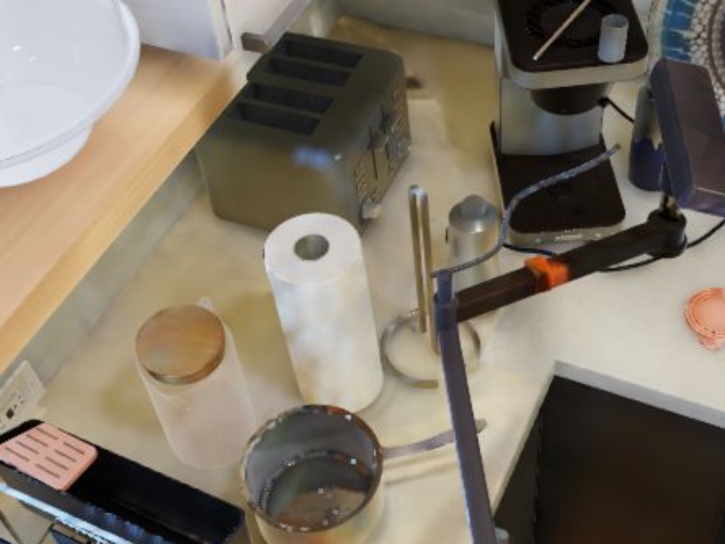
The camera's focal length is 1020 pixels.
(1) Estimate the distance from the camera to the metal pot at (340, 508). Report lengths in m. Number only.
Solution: 1.3
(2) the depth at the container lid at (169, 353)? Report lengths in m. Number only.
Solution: 1.2
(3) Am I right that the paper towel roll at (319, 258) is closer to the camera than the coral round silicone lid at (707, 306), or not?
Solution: Yes.
